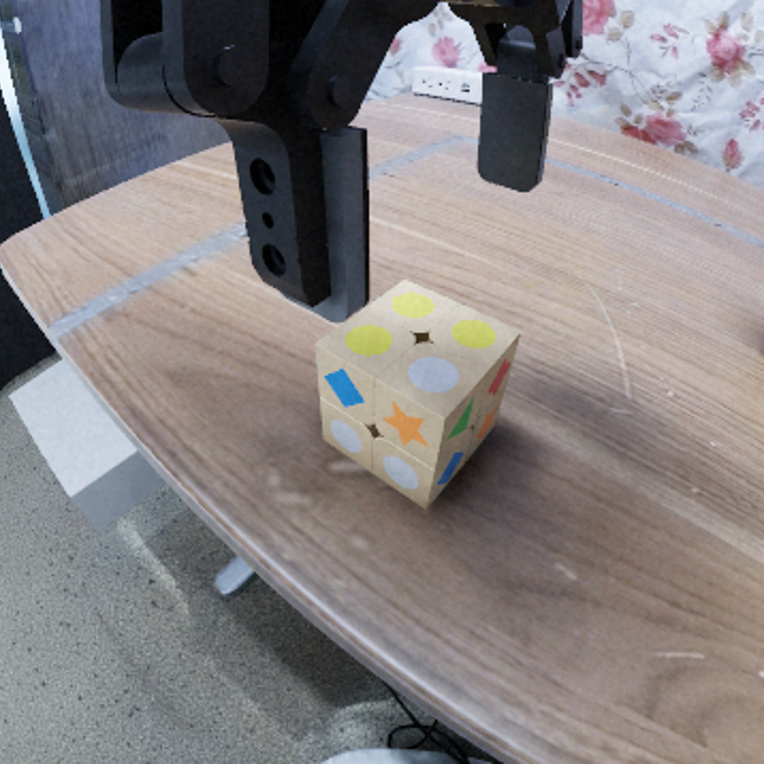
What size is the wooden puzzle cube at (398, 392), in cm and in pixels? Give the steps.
Physical size ~ 6.9 cm
Opposite edges: (352, 460), (460, 303)
Size in pixels = sqrt((460 - 352)**2 + (460 - 303)**2) = 191 px
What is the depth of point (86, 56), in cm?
120.3
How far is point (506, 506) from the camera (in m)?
0.153
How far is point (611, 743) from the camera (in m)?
0.085
